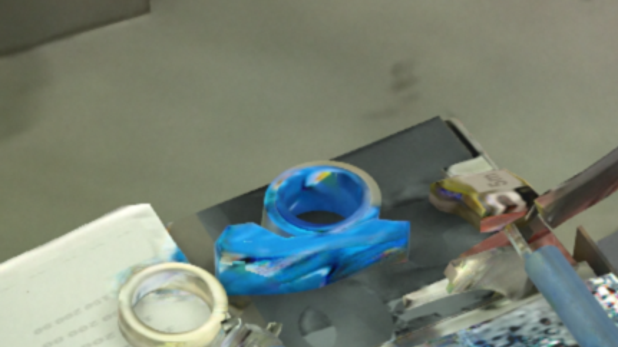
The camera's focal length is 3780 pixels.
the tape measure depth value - 3.5m.
